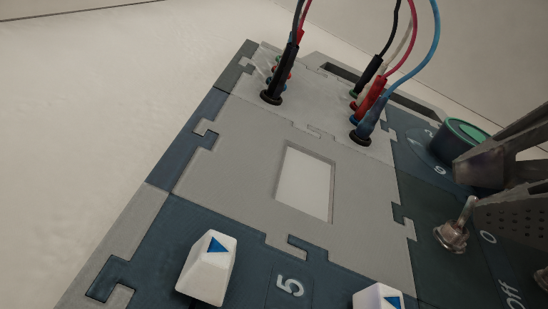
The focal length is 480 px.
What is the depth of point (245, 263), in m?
0.158
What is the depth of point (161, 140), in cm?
35.7
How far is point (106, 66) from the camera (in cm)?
41.5
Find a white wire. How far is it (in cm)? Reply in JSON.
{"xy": [400, 46], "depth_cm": 29.4}
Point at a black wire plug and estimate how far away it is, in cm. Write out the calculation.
Pixel: (283, 71)
Endpoints: (271, 97), (293, 47)
Span in pixels = √((293 - 271)² + (97 - 47)²) = 55 px
Physical span ≈ 3.1 cm
Depth = focal length × physical span / span in pixels = 480 × 3.1 / 55 = 27.1 cm
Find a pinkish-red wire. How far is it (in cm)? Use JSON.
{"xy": [412, 41], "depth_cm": 26.8}
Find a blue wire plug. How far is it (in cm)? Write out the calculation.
Pixel: (372, 116)
Endpoints: (359, 136), (385, 96)
Span in pixels = √((385 - 359)² + (136 - 96)²) = 48 px
Physical span ≈ 2.7 cm
Depth = focal length × physical span / span in pixels = 480 × 2.7 / 48 = 27.0 cm
